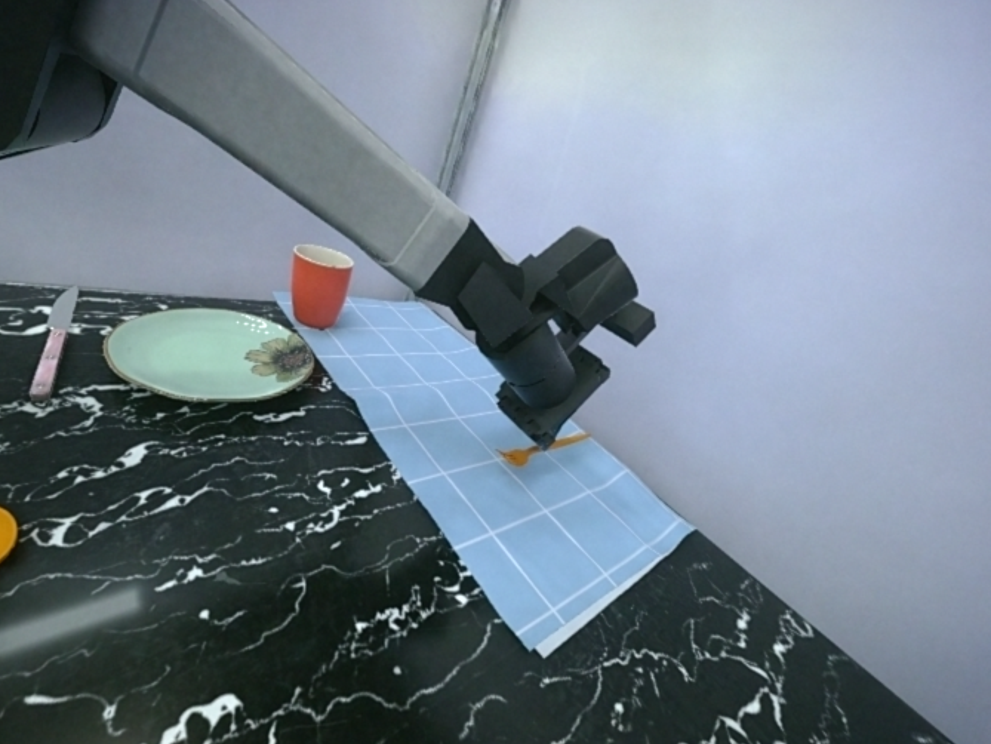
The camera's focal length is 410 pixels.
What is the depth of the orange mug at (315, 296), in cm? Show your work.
Physical size ≈ 12.4 cm
Opposite edges: (309, 327), (325, 247)
Apparent size = √((325 - 309)² + (327 - 247)²) = 82 px
Distance from the camera = focal length · physical size / apparent size = 410 · 12.4 / 82 = 62.0 cm
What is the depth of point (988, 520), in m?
0.352
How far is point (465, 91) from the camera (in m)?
0.694
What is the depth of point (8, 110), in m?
0.161
